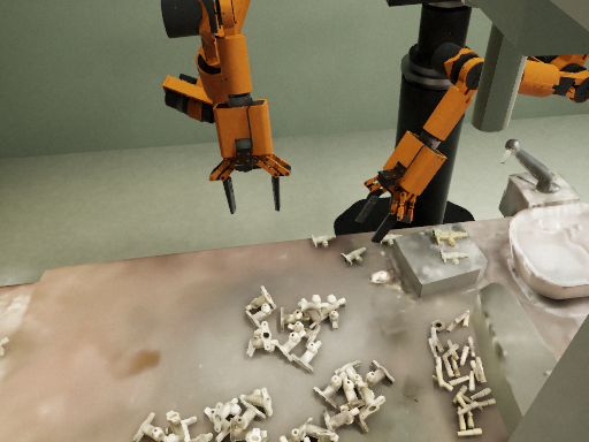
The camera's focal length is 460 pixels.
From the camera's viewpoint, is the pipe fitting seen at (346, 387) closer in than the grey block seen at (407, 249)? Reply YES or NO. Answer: YES
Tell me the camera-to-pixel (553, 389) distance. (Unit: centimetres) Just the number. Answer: 41
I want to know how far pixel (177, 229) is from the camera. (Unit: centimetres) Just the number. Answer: 220
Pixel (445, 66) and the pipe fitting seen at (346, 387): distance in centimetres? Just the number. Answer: 55
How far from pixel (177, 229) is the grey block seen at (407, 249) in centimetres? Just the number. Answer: 153
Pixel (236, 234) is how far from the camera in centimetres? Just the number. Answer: 215
